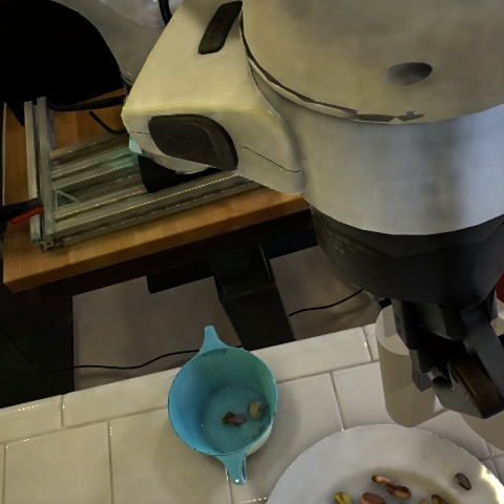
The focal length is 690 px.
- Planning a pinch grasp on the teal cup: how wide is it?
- approx. 9.8 centimeters
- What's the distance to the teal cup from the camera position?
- approx. 65.2 centimeters
